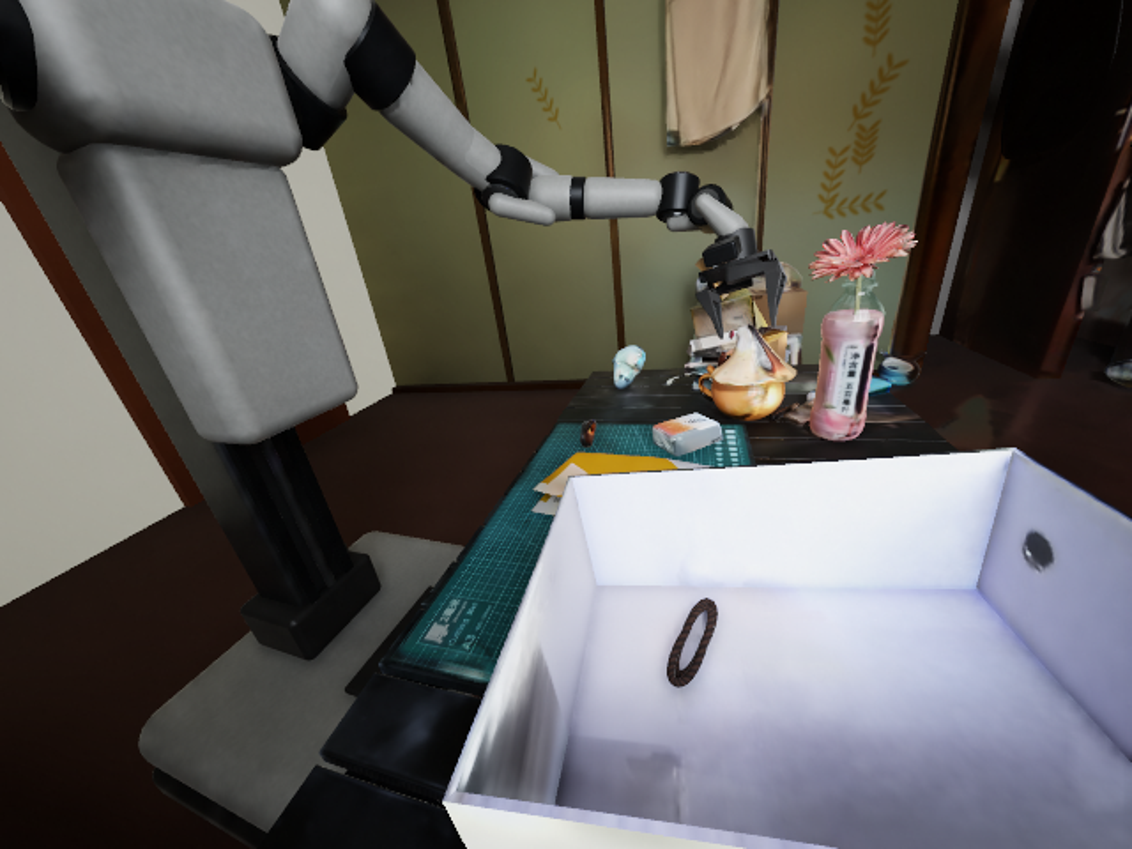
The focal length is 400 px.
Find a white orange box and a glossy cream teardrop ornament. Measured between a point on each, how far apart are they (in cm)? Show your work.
White orange box: pixel (696, 434), depth ≈ 53.8 cm
Glossy cream teardrop ornament: pixel (752, 351), depth ≈ 57.0 cm
Gap in the image plane ≈ 14.9 cm
Depth gap = 57.0 - 53.8 = 3.2 cm
Total distance = sqrt(gap in the image plane^2 + depth gap^2) = sqrt(14.9^2 + 3.2^2) = 15.2 cm
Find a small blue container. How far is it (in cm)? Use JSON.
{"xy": [906, 370], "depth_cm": 177.9}
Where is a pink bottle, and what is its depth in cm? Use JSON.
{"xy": [856, 356], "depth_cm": 47.6}
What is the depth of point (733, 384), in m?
0.57
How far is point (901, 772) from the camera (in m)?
0.20
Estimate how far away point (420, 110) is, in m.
0.52
